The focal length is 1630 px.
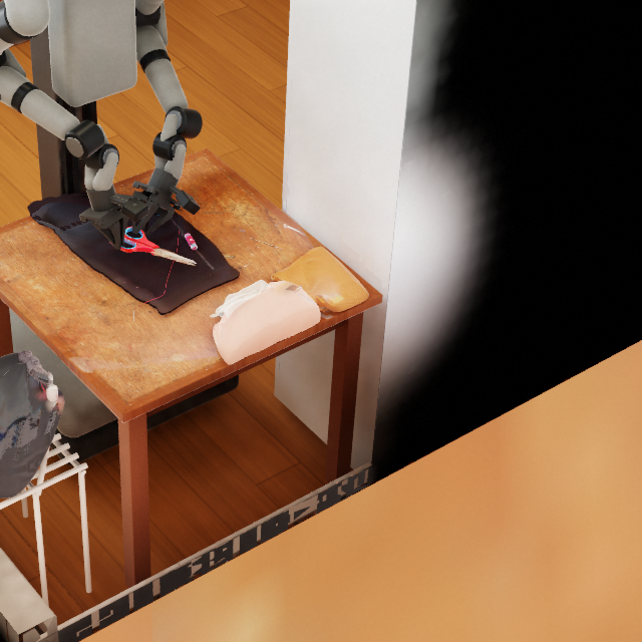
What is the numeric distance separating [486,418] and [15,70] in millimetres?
1421

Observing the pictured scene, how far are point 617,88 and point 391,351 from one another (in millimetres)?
756

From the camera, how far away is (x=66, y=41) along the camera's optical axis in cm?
326.5

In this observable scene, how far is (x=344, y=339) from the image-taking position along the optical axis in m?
3.49

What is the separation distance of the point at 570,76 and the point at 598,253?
23.51 inches

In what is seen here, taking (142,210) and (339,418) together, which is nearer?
(142,210)

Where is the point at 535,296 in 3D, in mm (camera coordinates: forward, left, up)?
(3803, -501, 58)

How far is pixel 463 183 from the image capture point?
133.16 inches

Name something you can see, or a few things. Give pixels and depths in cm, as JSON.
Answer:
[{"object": "pink pouch", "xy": [275, 322], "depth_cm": 324.8}]

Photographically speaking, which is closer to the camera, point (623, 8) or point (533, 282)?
point (623, 8)

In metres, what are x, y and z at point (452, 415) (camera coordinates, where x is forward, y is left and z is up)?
(3.863, -0.314, -0.225)

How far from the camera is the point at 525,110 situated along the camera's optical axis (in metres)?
3.38

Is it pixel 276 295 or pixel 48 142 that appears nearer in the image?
pixel 276 295

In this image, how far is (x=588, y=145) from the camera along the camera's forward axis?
3599 millimetres

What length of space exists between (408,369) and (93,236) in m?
0.76

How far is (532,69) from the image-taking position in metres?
3.32

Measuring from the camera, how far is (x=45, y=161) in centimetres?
364.8

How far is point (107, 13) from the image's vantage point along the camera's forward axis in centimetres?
327.8
